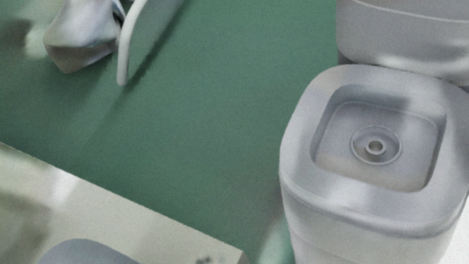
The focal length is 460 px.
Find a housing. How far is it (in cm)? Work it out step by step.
Pixel: (406, 152)
Edge pixels: (354, 261), (396, 70)
Apparent size = √((396 − 354)² + (261 − 70)²) = 196 px
Real size ≈ 9.1 cm
Depth = focal length × real size ÷ apparent size = 460 × 9.1 ÷ 196 = 21.4 cm
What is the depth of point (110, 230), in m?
0.323
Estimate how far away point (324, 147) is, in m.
0.217
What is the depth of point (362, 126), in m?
0.219
